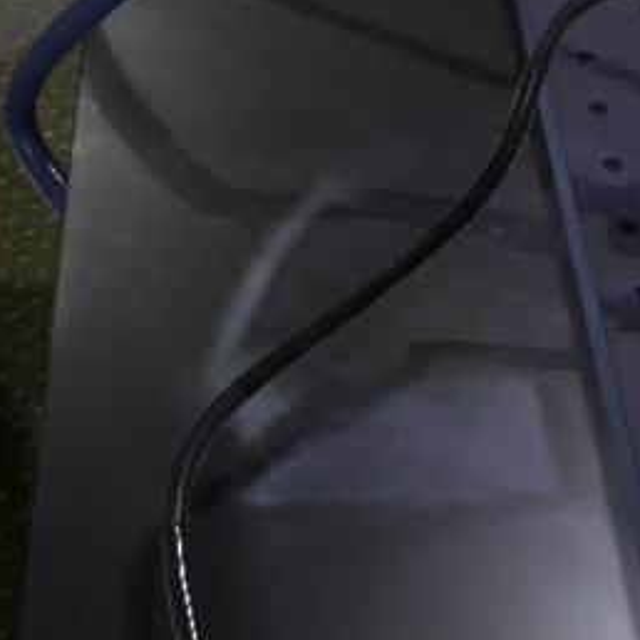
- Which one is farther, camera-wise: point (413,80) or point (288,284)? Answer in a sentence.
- Comparing point (288,284) and point (413,80), the more distant object is point (413,80).
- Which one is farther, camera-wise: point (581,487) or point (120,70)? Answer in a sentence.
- Comparing point (120,70) and point (581,487), the more distant object is point (120,70).
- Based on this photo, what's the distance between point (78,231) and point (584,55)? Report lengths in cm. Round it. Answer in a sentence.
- The Euclidean distance from point (78,231) to point (584,55) measures 16 cm.
